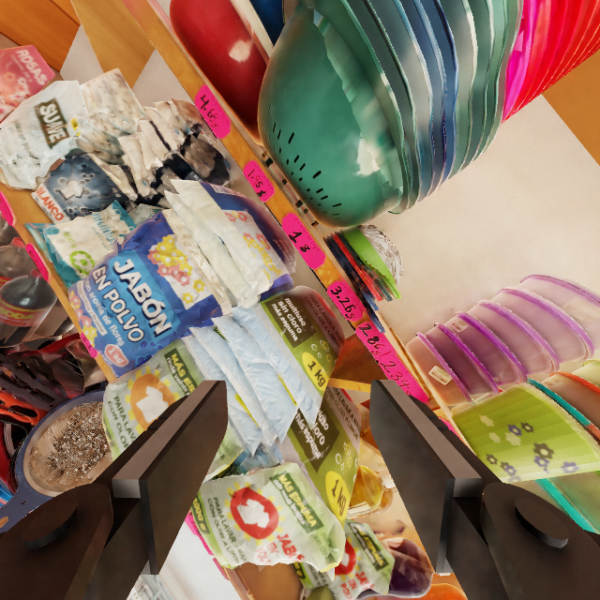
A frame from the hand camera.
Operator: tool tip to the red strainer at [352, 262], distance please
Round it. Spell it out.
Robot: Twenty-four centimetres.
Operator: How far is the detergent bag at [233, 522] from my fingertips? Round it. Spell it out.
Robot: Thirty-one centimetres.
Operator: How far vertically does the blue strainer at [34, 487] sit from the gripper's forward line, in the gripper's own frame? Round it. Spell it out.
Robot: Twenty-three centimetres down.
